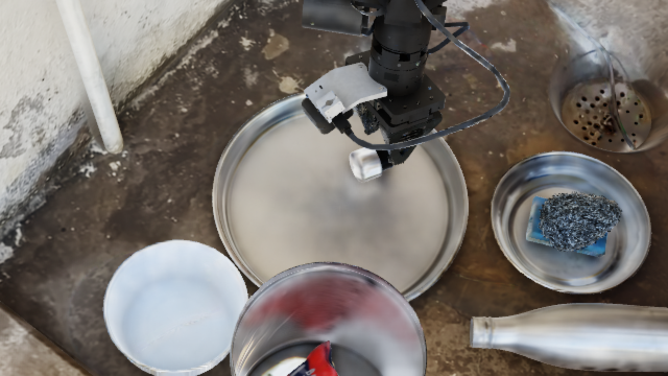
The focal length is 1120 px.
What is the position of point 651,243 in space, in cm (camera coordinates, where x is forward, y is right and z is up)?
(125.2, 35.4, -6.2)

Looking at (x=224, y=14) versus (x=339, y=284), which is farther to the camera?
(x=224, y=14)

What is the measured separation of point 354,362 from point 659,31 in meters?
0.586

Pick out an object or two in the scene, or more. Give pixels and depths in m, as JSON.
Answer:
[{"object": "white wall pipe", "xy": [72, 20], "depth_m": 1.048}, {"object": "white bowl", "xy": [151, 292], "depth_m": 1.186}, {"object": "steel water bottle", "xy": [570, 342], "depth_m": 1.119}]

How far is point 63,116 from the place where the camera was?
1.177m

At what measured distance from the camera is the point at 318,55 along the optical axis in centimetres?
135.0

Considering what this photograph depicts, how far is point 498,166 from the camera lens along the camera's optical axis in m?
1.295

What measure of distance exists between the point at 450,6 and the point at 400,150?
282 mm

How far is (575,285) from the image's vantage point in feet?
3.993

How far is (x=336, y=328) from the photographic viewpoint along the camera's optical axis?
1136 millimetres

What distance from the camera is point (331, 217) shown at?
4.092ft

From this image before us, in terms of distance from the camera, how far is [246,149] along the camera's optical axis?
1.279 meters

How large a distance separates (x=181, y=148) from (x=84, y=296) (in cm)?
20.6

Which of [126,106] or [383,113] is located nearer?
[383,113]

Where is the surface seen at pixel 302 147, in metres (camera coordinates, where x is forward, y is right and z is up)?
(1.287, -0.036, 0.046)

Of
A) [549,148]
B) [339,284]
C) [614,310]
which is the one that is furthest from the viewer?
[549,148]

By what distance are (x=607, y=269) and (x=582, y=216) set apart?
75 mm

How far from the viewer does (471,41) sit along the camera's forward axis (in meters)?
1.378
